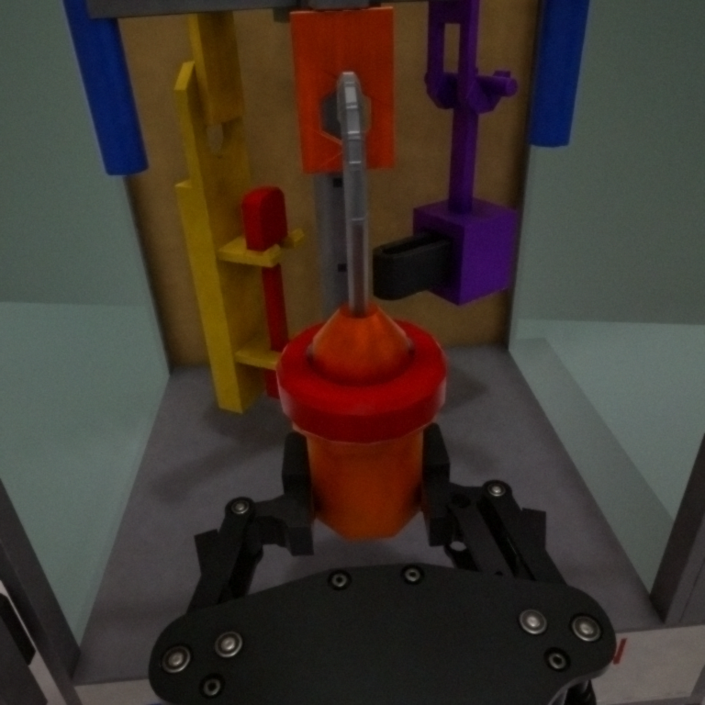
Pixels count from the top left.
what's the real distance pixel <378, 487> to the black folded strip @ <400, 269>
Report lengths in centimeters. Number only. 10.2
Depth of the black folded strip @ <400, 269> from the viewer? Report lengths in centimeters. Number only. 22.9
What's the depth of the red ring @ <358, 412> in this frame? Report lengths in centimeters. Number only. 13.2
